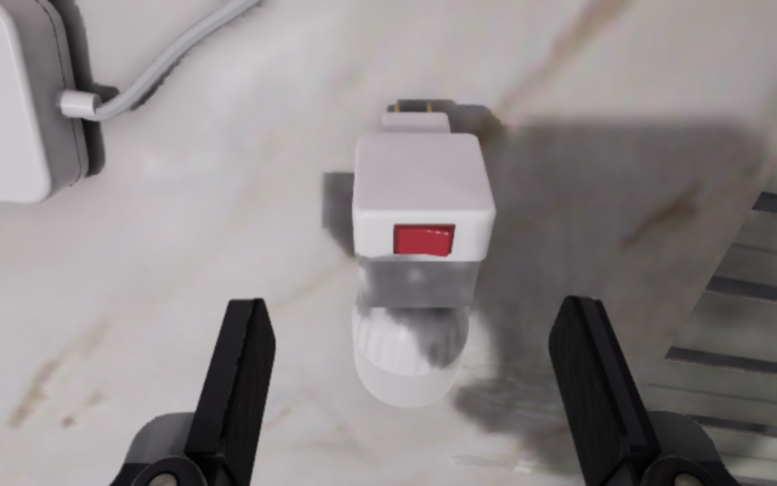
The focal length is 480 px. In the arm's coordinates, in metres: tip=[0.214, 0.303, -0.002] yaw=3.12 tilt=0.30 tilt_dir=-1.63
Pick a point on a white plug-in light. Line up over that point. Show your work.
White plug-in light: pixel (402, 215)
Going straight down, the gripper lands at: (408, 253)
Offset right in the image ~ -0.001 m
Offset up in the image ~ 0.015 m
Image right, in the arm's axes = (cos(yaw), sin(yaw)) = (cos(3.12), sin(3.12)) = (-1.000, 0.022)
Image up, in the arm's axes = (-sin(yaw), cos(yaw)) = (-0.022, -1.000)
Move = offset right * image right + offset up * image up = -0.001 * (-1.000, 0.022) + 0.015 * (-0.022, -1.000) = (0.001, -0.015) m
New position = tip + move = (0.214, 0.303) + (0.001, -0.015) = (0.215, 0.288) m
Distance to move = sqrt(0.001**2 + (-0.015)**2) = 0.015 m
Already lined up (within 0.02 m)? 0.015 < 0.02, so yes
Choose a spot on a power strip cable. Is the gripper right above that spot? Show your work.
Power strip cable: pixel (231, 12)
Going straight down, the gripper lands at: (408, 253)
Offset right in the image ~ -0.061 m
Offset up in the image ~ 0.064 m
Image right, in the arm's axes = (cos(yaw), sin(yaw)) = (cos(3.12), sin(3.12)) = (-1.000, 0.022)
Image up, in the arm's axes = (-sin(yaw), cos(yaw)) = (-0.022, -1.000)
Move = offset right * image right + offset up * image up = -0.061 * (-1.000, 0.022) + 0.064 * (-0.022, -1.000) = (0.060, -0.065) m
New position = tip + move = (0.214, 0.303) + (0.060, -0.065) = (0.274, 0.238) m
Distance to move = sqrt(0.060**2 + (-0.065)**2) = 0.088 m
Lined up (within 0.02 m)? 0.088 >= 0.02, so no
